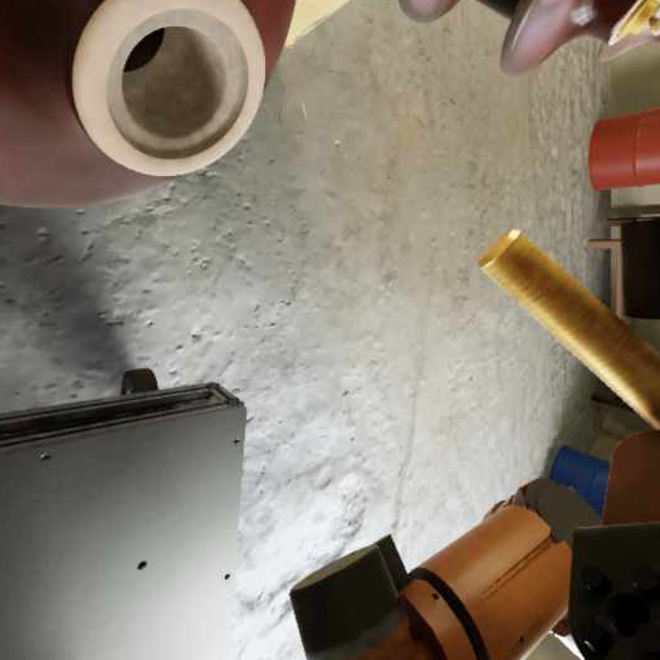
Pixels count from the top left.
Prompt: Based on this photo, what's the distance between the surface at column 165, row 96 and the surface at column 604, row 321 (millimeters)?
Response: 119 mm

Prompt: Judge whether the surface at column 604, row 321 lies more than 46 mm away from the camera. Return a boolean.
Response: true

Prompt: Depth to the surface at column 614, row 556, please. Answer in millimeters.
Response: 69 mm

Prompt: I want to know how far the surface at column 426, row 265 is from the surface at column 170, row 399. Answer in millimeters.
Response: 1240 mm

Prompt: Pick the nearer of the surface at column 126, row 316 and the surface at column 18, row 343.
Response: the surface at column 18, row 343

Prompt: the surface at column 426, row 265 further from lens than the surface at column 170, row 399
Return a boolean.
Response: true

Prompt: What is the distance between the camera and the surface at column 165, row 96 (millimeters)?
Response: 82 mm

Prompt: How distant is the surface at column 614, row 556 from the surface at column 18, row 343 (millimeters)?
Response: 936 mm

